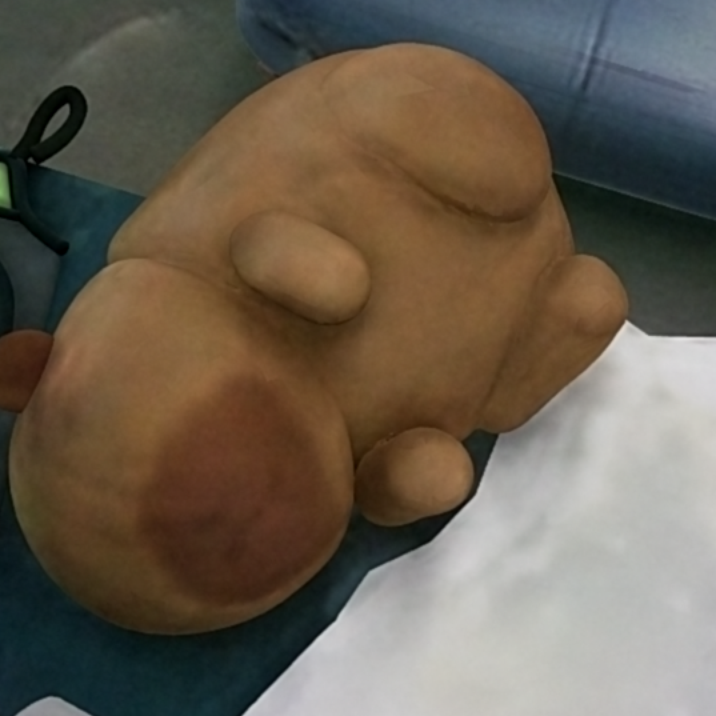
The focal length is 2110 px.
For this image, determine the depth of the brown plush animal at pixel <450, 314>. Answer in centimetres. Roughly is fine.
~65 centimetres
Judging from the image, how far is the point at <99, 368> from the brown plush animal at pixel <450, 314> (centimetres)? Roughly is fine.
~11 centimetres
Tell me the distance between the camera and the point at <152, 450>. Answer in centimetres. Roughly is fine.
~61 centimetres
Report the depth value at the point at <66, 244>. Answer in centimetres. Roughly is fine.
~76 centimetres
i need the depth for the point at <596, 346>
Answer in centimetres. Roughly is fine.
~69 centimetres
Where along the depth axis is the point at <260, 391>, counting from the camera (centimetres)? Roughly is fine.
~62 centimetres
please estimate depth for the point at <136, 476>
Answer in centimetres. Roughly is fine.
~61 centimetres
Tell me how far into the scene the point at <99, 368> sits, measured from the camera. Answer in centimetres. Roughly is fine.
~62 centimetres
